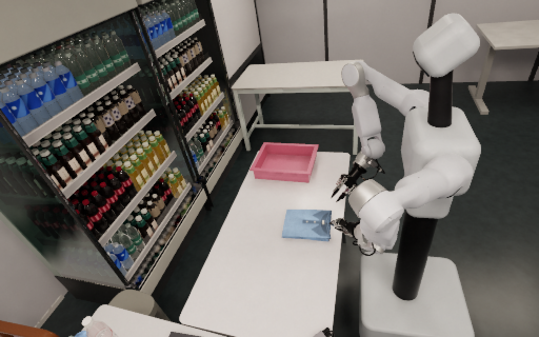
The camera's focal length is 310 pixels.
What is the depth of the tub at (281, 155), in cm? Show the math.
Actual size ≈ 35.7 cm
Edges: (254, 159), (314, 163)
Size in the image = √((314 − 254)² + (163 − 159)²) = 60 px
Distance = focal length × actual size ÷ size in the image = 310 × 35.7 ÷ 60 = 184.4 cm
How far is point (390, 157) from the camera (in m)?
3.003
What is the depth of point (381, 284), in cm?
172.7
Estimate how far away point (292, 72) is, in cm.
308.9
